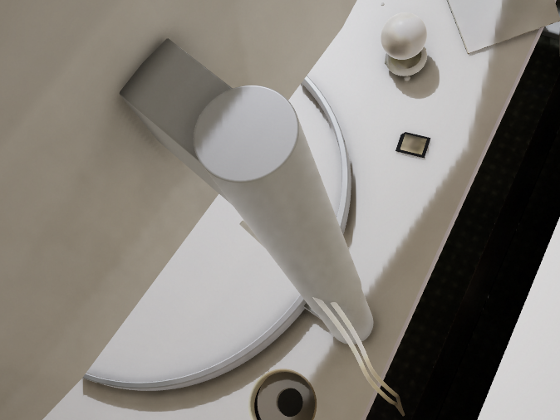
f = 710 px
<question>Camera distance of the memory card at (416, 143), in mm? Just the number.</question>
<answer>760</answer>
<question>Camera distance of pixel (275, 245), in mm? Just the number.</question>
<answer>389</answer>
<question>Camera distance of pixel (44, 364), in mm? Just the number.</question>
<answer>454</answer>
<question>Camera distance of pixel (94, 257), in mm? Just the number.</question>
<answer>435</answer>
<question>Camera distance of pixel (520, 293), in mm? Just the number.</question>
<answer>1463</answer>
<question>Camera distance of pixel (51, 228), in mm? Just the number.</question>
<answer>381</answer>
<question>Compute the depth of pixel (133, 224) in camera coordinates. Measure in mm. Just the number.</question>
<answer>453</answer>
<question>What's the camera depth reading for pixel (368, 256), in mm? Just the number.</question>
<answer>734</answer>
